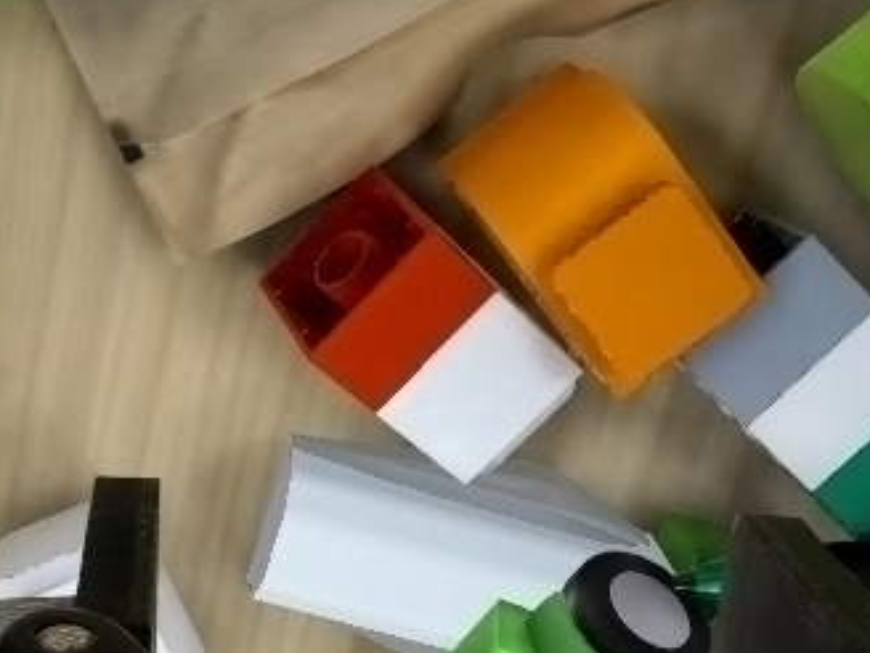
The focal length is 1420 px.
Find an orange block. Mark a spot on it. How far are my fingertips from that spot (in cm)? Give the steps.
Where the fingertips would meet: pixel (437, 550), depth: about 17.3 cm
Orange block: pixel (616, 176), depth: about 24.4 cm
Ahead = object depth - fingertip depth = 24.4 - 17.3 = 7.1 cm
Right of the fingertips: about 4.2 cm
Down from the fingertips: about -5.8 cm
Total distance = sqrt(ahead^2 + right^2 + down^2) = sqrt(7.1^2 + 4.2^2 + (-5.8)^2) = 10.1 cm
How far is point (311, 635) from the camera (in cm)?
31.4
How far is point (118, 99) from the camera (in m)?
0.267
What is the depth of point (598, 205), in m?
0.245
